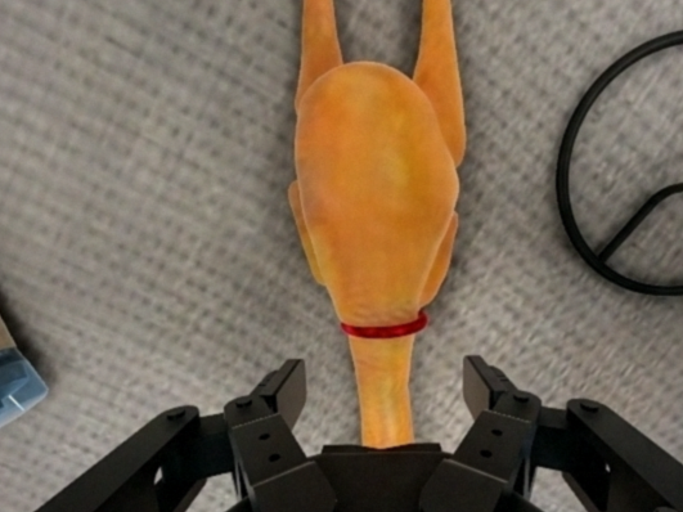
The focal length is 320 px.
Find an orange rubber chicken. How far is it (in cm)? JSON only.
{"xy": [378, 219], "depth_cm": 11.5}
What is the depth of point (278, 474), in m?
0.065
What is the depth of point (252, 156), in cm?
16.4
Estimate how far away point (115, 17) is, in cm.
15.4
